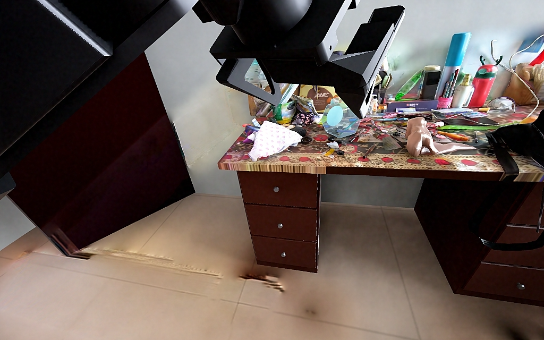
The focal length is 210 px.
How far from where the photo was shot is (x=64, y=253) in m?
1.430

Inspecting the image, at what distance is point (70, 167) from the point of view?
1289 millimetres

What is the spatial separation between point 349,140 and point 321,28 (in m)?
0.755

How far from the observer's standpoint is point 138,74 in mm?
1348

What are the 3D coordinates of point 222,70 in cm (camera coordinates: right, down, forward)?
(-4.8, -9.7, 20.7)

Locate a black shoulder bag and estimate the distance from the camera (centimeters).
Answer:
(526, 139), 63.8 centimeters

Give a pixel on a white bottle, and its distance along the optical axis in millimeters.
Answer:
(456, 99), 981 millimeters

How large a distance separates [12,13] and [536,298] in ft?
5.206

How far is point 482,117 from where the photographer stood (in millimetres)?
878

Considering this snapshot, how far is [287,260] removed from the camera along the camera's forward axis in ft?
3.761

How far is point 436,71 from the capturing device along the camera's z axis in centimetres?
95.2

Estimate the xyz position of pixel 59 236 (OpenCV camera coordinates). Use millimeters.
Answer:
(-1377, 429, 1376)

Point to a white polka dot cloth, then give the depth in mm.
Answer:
(274, 134), 812 mm

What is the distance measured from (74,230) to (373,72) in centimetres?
194.8

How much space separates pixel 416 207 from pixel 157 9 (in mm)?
1744

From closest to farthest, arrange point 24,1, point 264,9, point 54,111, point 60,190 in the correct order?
point 24,1
point 54,111
point 264,9
point 60,190

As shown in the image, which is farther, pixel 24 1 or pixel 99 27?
pixel 99 27

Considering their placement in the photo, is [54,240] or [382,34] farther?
[54,240]

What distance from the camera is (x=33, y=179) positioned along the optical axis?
120.3 centimetres

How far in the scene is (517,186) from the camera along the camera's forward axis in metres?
0.704
